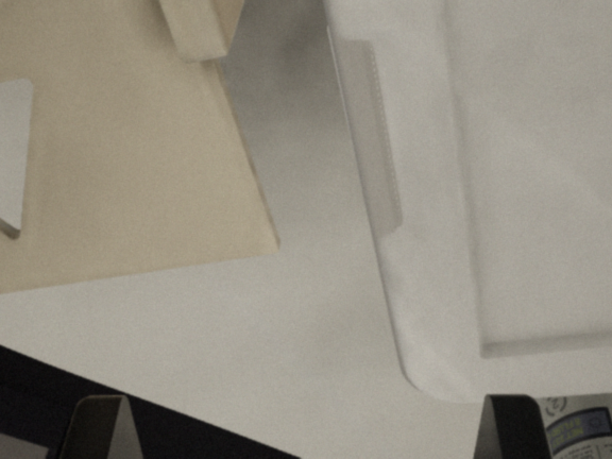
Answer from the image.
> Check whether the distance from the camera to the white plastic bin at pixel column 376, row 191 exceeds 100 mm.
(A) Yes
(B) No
A
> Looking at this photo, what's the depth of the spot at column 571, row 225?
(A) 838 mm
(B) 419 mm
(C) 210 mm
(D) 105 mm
C
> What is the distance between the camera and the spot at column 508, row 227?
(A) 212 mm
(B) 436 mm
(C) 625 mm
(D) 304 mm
A
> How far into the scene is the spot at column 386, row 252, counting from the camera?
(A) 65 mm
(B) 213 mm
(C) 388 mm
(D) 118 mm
B
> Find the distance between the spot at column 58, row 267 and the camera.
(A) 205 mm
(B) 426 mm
A
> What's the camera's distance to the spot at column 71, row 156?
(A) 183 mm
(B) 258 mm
A
